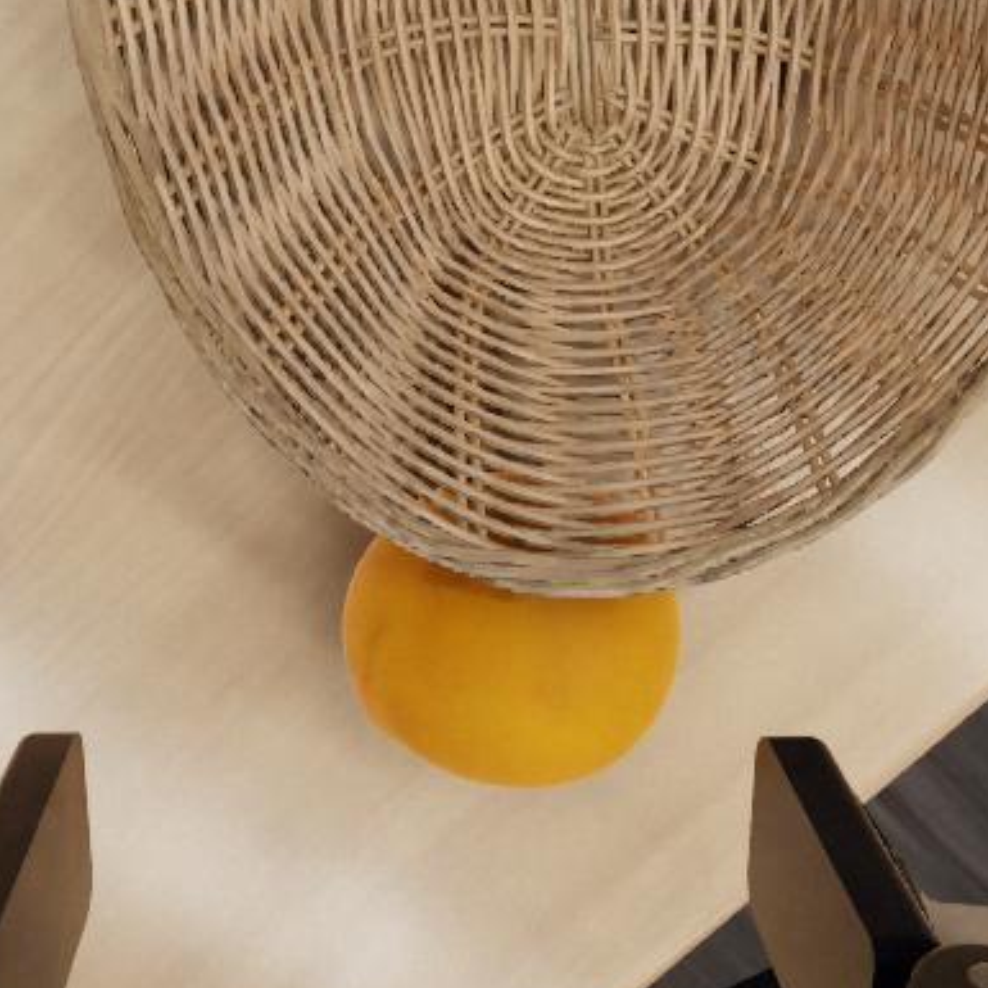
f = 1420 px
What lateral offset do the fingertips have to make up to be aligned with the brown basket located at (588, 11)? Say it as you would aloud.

Thirty-one millimetres right.

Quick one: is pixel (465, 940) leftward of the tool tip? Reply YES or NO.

NO.

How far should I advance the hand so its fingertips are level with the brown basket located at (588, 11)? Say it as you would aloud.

One hundred seven millimetres.

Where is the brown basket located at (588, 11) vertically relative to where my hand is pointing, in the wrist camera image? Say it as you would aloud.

Eighty-six millimetres up.

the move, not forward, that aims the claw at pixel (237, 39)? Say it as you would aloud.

Twenty-eight millimetres left and eighty-two millimetres up.

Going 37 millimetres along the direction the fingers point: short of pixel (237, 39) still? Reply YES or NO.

YES.

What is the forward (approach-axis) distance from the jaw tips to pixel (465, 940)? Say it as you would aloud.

One hundred six millimetres.

